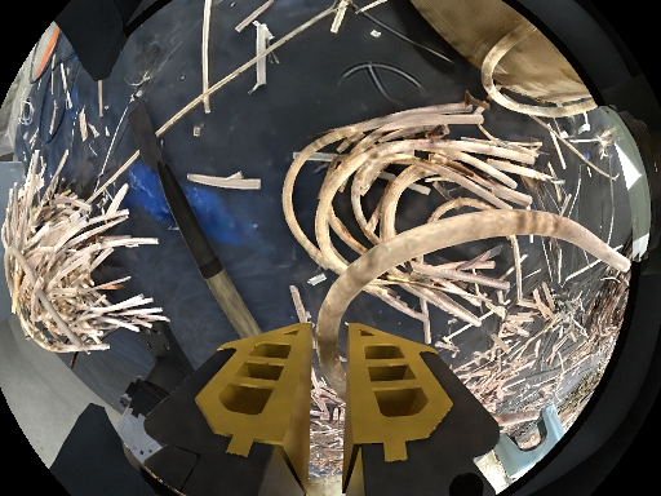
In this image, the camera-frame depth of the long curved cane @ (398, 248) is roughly 0.07 m.
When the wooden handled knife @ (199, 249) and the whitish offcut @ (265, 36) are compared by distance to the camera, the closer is the whitish offcut.
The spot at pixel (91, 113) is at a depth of 0.18 m.
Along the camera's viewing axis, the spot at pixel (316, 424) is 0.43 m out.
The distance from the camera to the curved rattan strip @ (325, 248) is 0.20 m.
